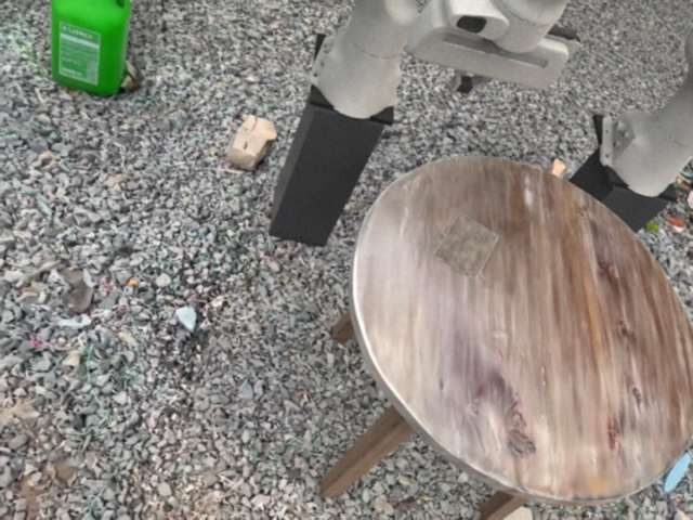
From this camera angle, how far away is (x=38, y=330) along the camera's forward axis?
139.4 cm

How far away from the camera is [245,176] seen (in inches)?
69.41

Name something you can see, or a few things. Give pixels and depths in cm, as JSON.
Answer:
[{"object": "beige block", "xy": [258, 130], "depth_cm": 181.5}, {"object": "round brown wooden table", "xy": [517, 380], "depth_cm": 101.5}]

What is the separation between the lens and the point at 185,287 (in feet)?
5.085

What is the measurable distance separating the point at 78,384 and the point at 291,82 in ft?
3.474

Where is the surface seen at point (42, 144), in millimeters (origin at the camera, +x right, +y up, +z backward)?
(-716, 272, -1640)

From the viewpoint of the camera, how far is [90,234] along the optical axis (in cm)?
155.8

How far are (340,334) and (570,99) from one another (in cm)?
140.4

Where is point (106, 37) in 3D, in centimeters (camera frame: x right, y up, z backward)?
(-56.3, 52.2, -163.3)

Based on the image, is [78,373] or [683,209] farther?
[683,209]

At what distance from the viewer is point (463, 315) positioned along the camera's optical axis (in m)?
1.051

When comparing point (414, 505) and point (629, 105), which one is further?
point (629, 105)

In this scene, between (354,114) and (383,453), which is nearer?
(383,453)

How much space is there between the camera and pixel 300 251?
1.692m

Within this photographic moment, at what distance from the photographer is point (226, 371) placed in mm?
1463

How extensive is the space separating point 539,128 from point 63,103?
1.439 m

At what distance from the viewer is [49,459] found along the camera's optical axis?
1266 mm

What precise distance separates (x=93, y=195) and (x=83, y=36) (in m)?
0.377
